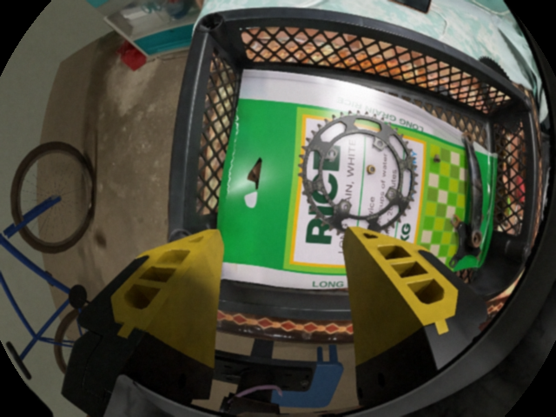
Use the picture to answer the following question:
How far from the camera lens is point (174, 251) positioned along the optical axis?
7.5 cm

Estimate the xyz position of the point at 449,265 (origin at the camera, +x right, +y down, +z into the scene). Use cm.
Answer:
(28.2, 9.4, 26.0)

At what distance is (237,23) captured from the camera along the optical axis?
0.168 metres

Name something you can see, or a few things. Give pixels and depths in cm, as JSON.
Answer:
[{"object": "black plastic crate", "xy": [216, 36], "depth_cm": 17.7}, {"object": "grey chainring", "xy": [318, 184], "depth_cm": 26.2}, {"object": "green rice sack", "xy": [271, 249], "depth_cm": 26.9}]

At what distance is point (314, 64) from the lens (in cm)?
23.6

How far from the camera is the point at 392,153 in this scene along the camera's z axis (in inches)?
10.09

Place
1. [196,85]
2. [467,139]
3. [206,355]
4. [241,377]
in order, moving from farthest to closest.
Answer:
[241,377]
[467,139]
[196,85]
[206,355]

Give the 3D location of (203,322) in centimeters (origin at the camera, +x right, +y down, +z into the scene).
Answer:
(-2.9, 4.5, 7.1)

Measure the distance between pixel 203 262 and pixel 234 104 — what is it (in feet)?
0.819

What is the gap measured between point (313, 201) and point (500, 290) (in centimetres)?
36.5

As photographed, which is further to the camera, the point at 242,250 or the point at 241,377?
the point at 241,377

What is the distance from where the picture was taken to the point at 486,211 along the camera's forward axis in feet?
0.794

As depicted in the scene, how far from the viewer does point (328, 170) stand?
0.264 meters

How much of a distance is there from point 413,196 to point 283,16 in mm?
281

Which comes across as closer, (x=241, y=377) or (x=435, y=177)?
(x=435, y=177)

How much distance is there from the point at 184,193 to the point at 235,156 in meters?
0.094

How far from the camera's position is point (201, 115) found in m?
0.192

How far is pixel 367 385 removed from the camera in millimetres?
58
